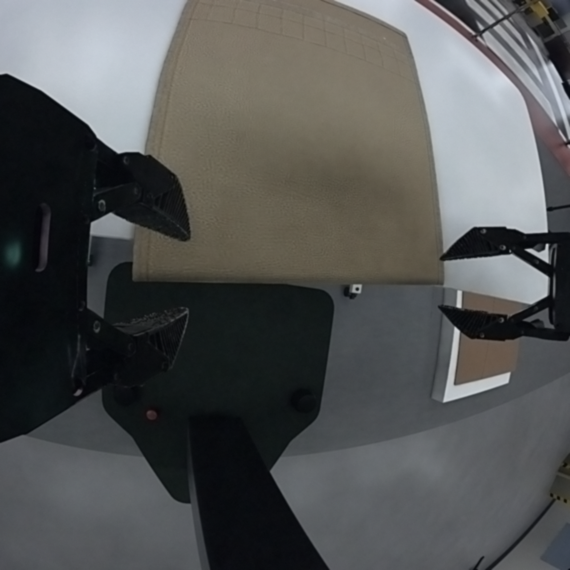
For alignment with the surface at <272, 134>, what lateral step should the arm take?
56 millimetres right
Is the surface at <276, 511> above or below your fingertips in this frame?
Below
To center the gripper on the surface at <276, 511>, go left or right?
Right
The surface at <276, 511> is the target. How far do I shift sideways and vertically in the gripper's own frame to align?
46 millimetres right and 363 millimetres down
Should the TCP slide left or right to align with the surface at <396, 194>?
Right
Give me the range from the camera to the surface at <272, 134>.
~248 millimetres
